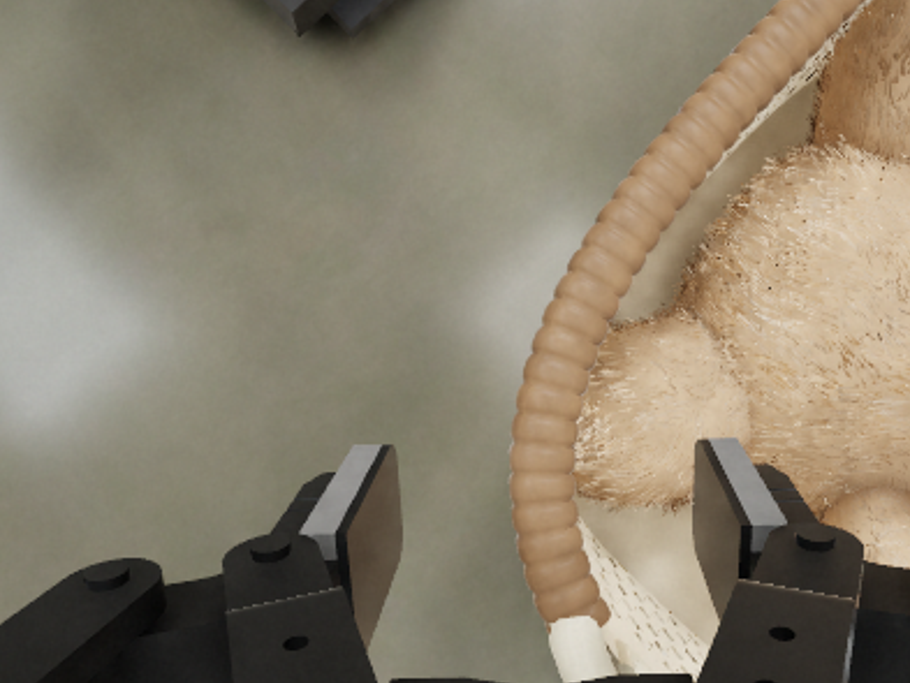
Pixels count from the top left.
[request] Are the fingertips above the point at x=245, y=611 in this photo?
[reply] Yes
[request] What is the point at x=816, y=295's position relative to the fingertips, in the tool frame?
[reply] Right 7.8 centimeters; up 1.4 centimeters; forward 11.1 centimeters
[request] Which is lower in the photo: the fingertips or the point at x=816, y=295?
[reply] The fingertips
